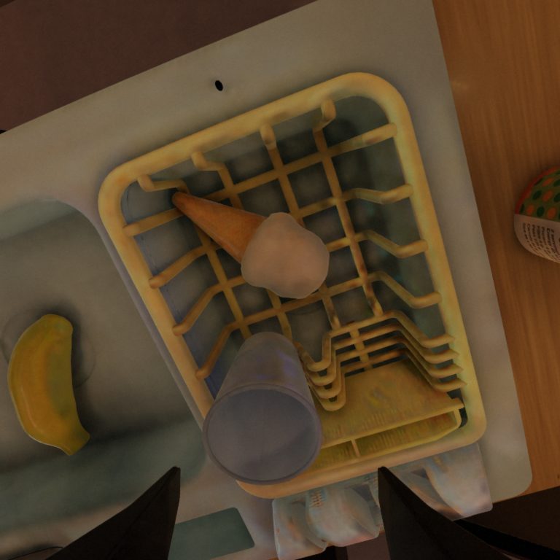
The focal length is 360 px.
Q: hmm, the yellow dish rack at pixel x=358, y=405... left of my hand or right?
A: right
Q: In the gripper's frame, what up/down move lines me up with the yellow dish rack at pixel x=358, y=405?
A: You'd move 1.1 cm up.
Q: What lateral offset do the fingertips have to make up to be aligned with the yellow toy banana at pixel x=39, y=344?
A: Roughly 14.5 cm to the left.
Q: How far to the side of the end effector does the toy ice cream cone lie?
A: 0.7 cm to the left or so.
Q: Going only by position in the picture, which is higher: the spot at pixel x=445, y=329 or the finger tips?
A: In the picture, the spot at pixel x=445, y=329 appears higher than the finger tips.
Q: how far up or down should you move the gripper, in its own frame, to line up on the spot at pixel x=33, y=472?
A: Shift 5.1 cm down.
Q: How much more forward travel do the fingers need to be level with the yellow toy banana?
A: About 8.5 cm, forward only.
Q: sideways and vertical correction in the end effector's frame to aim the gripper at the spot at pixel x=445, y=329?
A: Move the gripper 7.9 cm to the right and 5.4 cm up.
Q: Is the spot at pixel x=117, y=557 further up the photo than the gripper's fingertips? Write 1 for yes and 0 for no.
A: 0.
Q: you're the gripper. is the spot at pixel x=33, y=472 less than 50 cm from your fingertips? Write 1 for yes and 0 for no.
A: 1
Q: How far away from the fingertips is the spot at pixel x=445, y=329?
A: 10.2 cm in a straight line.
